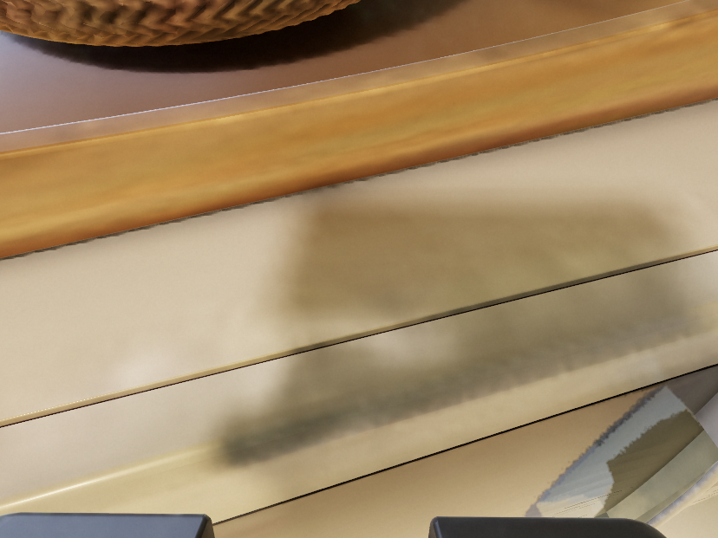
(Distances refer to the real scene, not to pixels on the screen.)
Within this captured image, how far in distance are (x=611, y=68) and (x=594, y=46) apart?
0.016 m

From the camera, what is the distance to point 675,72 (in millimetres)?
173

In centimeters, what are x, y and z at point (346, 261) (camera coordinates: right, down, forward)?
(-0.4, -0.2, 15.3)

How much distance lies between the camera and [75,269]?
15.0 centimetres

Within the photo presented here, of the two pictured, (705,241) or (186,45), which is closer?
(705,241)

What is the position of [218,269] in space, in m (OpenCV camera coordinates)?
(-0.038, 0.000, 0.151)

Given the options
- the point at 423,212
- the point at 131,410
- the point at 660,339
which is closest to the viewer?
the point at 131,410

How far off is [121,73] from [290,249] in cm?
10.2

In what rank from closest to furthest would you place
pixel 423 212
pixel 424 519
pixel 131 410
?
pixel 131 410 < pixel 423 212 < pixel 424 519

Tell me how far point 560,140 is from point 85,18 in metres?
0.148

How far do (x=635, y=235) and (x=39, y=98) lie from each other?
19.5 cm

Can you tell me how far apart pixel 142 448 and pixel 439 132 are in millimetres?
112

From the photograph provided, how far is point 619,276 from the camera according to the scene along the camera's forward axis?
0.152 m

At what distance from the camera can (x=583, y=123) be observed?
0.185 meters

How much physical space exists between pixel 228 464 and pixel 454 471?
7.6 cm

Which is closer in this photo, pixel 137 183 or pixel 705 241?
pixel 137 183

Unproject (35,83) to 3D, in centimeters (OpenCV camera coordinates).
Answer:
(-11.3, -6.5, 19.5)

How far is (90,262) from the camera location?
0.496 feet

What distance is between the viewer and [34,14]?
5.83 inches

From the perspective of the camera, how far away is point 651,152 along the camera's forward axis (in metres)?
0.186

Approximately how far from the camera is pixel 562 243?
0.159 m

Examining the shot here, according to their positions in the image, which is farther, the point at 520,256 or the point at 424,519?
the point at 424,519

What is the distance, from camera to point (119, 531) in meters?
0.044
